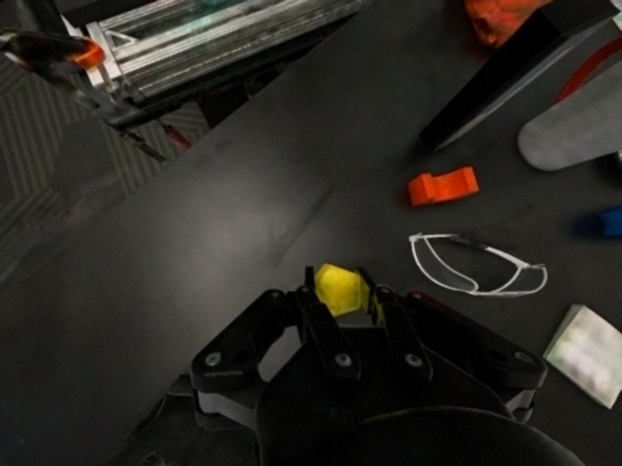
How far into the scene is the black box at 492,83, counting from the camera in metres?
0.162 m
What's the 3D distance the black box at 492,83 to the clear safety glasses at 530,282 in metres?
0.208 m
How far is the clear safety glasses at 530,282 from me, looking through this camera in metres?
0.208 m
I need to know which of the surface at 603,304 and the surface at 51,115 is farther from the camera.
the surface at 51,115
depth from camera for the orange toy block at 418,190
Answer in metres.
0.219 m
